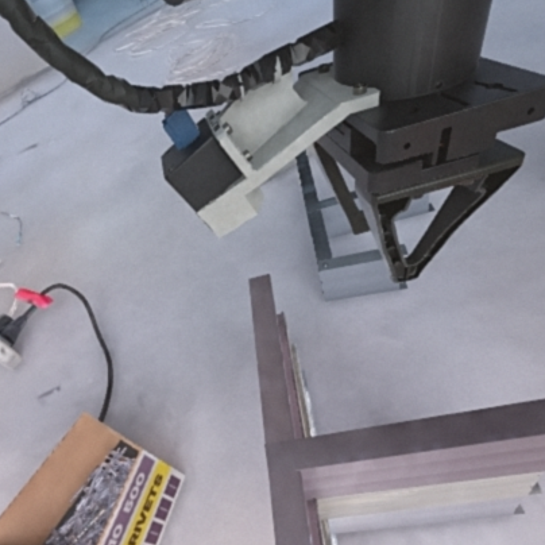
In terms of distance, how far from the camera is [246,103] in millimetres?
186

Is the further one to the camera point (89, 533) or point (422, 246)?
point (89, 533)

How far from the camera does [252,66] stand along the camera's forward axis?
0.176m

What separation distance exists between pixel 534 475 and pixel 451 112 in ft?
0.643

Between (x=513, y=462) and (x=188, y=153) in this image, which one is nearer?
(x=188, y=153)

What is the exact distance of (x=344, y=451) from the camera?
202 millimetres

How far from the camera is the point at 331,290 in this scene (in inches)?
17.69

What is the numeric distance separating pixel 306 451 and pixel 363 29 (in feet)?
0.614

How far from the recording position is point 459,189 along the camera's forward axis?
0.709 feet

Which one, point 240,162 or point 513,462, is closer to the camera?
point 240,162

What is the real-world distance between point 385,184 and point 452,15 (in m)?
0.059

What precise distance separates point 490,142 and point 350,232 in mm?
350

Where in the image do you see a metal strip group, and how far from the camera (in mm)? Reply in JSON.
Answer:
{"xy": [448, 444], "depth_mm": 198}

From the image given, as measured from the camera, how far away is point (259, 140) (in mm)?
198

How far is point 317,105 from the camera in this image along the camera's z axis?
0.617 feet

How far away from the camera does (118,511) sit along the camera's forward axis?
10.25 inches

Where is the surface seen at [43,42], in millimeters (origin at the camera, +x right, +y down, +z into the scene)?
(-79, -79, 130)

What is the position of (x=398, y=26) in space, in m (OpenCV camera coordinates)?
(0.042, -0.088, 0.169)
